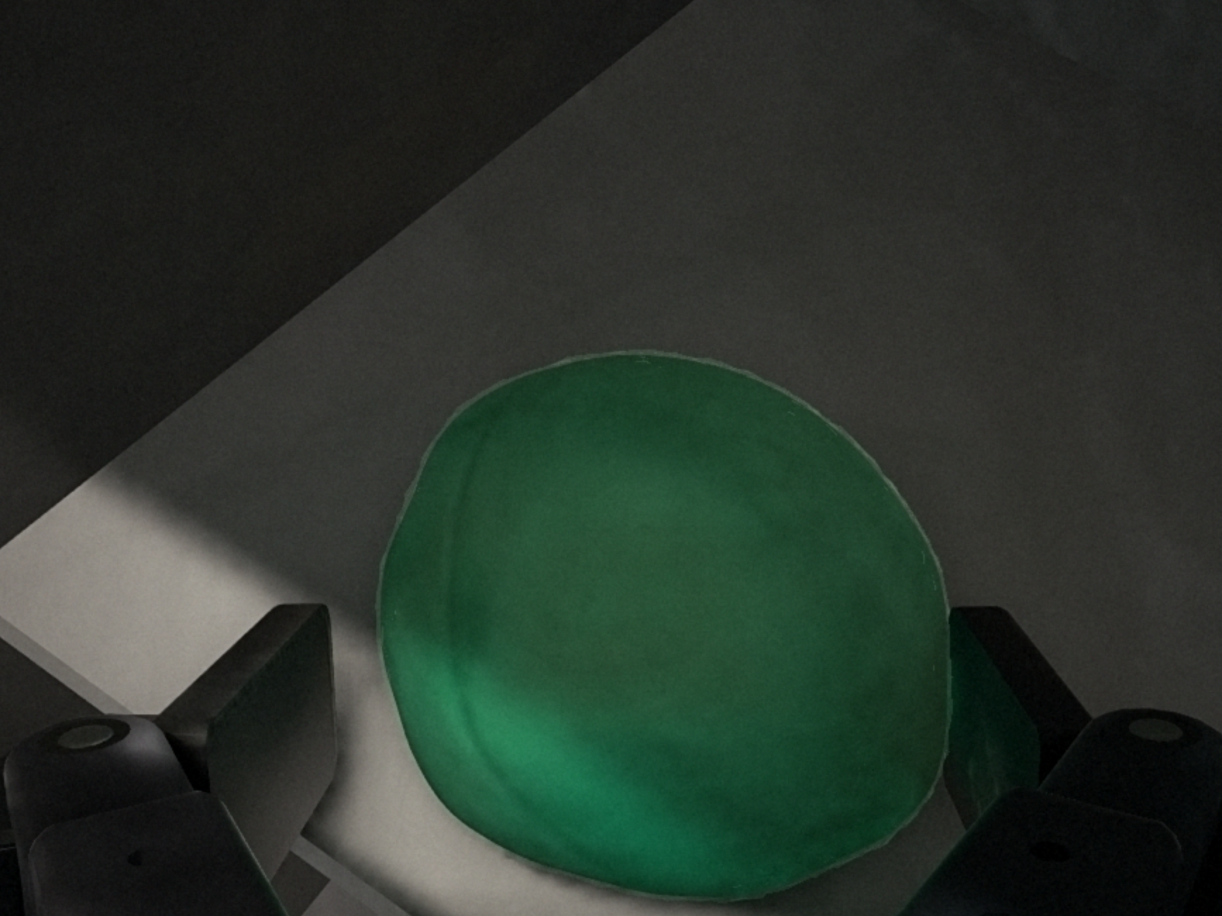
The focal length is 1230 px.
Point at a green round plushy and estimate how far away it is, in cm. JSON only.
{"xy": [650, 706], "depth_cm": 11.6}
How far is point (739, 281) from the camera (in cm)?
22.9
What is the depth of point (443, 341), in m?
0.21
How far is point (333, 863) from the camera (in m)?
0.15
